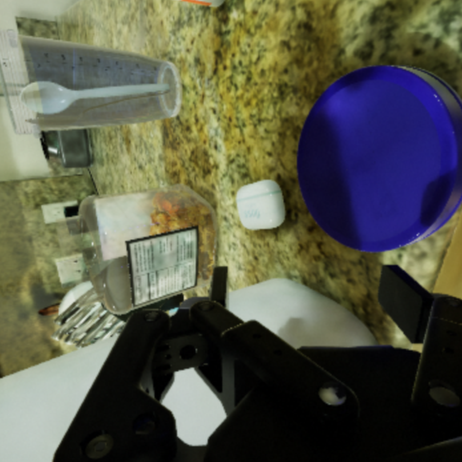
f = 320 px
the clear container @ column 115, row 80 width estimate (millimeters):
90
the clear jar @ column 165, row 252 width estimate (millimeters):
142
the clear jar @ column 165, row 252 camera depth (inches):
14.7
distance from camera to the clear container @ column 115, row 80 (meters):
0.351
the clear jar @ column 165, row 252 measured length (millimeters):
205
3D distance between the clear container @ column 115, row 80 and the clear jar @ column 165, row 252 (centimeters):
19.6
